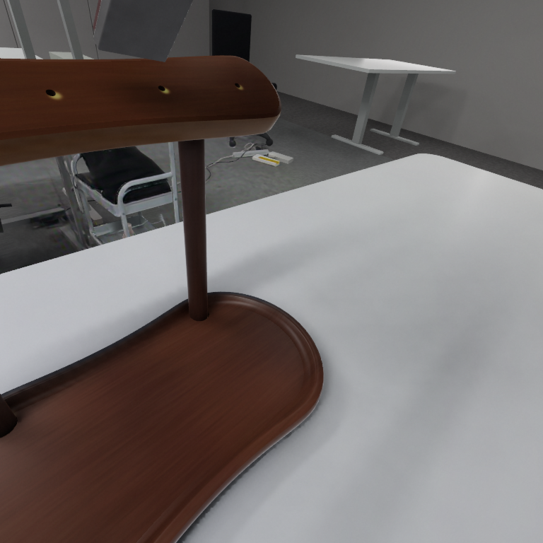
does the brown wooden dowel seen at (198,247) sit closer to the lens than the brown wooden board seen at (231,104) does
No.

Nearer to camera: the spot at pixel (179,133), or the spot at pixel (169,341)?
The spot at pixel (179,133).

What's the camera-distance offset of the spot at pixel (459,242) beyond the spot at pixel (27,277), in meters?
0.141 m.

